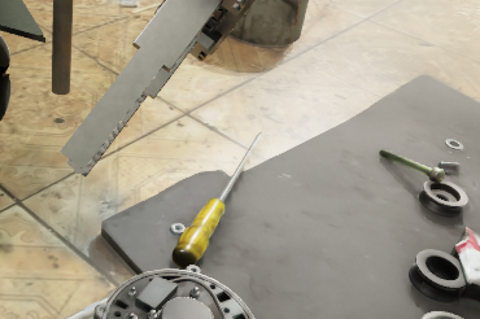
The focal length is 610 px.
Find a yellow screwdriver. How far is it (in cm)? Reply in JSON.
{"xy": [182, 253], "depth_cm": 60.6}
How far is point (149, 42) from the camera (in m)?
0.259
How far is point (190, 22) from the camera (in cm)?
26.1
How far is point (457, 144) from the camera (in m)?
0.884
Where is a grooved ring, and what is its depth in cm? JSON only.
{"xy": [418, 278], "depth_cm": 63.5}
